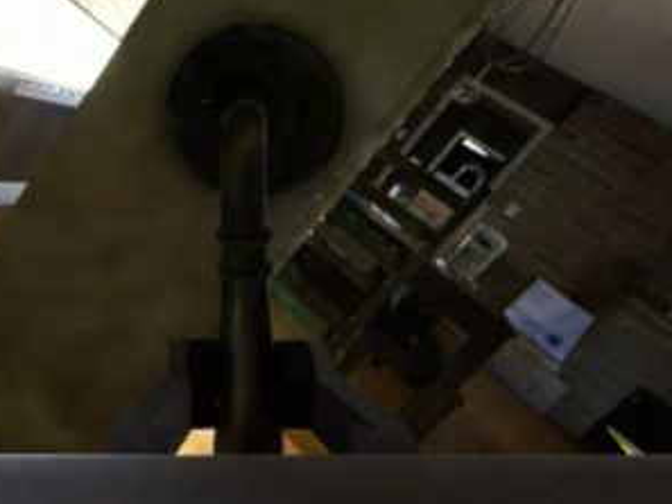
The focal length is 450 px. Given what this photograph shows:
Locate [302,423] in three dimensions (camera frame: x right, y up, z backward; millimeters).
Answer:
(-15, -43, -144)

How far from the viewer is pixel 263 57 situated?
15.2cm

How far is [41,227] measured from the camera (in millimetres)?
172

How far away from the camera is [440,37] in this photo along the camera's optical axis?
167 mm

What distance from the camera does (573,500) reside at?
0.111 meters

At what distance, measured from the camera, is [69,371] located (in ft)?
0.648

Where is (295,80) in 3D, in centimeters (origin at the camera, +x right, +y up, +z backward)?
(-1.7, 6.4, -15.7)

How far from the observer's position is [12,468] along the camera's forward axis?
85 mm

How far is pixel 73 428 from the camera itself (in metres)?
0.208

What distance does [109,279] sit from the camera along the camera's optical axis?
0.604 feet

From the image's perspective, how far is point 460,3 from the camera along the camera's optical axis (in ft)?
0.536
